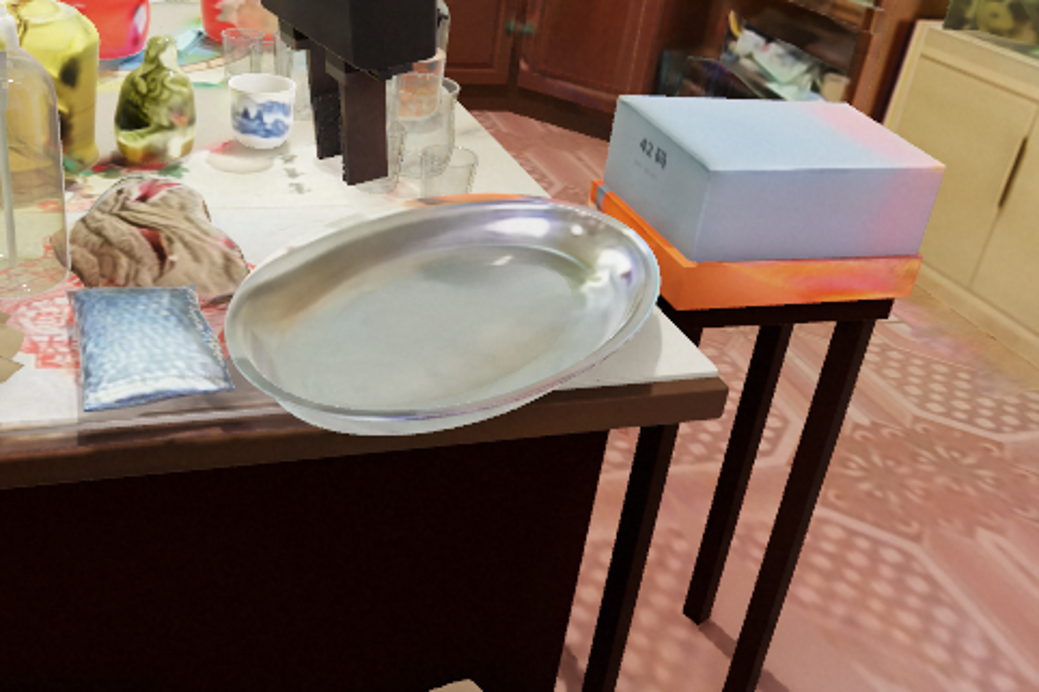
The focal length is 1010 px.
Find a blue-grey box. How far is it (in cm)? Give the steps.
Location: (671, 175)
Edge pixels: (588, 200), (931, 212)
Size in pixels = √((931 - 588)² + (212 - 200)²) = 343 px
Real size ≈ 27.6 cm
Distance = focal length × real size / size in pixels = 1010 × 27.6 / 343 = 81.3 cm
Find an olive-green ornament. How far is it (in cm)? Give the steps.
Location: (149, 102)
Edge pixels: (155, 34), (155, 163)
Size in pixels = 163 - 34 = 129 px
Real size ≈ 11.2 cm
Distance = focal length × real size / size in pixels = 1010 × 11.2 / 129 = 87.7 cm
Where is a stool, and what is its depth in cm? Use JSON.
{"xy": [762, 361], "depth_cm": 102.0}
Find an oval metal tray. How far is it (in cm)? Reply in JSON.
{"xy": [335, 341], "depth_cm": 64.8}
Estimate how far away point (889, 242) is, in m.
0.82
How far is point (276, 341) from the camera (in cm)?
63.8
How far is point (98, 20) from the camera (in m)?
1.13
